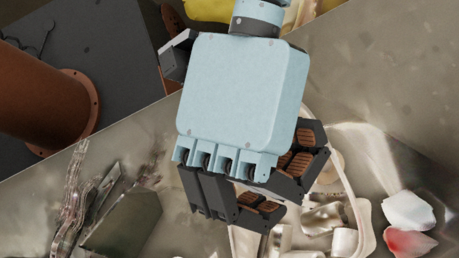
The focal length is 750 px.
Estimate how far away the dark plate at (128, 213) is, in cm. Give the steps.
Actual span ≈ 8.2 cm
Opposite edges: (105, 256), (144, 187)
Span in the image = √((144 - 105)² + (256 - 187)²) = 79 px
Depth = focal length × actual span / span in the image = 750 × 8.2 / 79 = 77.8 cm
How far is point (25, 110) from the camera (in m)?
1.340
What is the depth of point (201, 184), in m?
0.631
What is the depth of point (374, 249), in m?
0.710
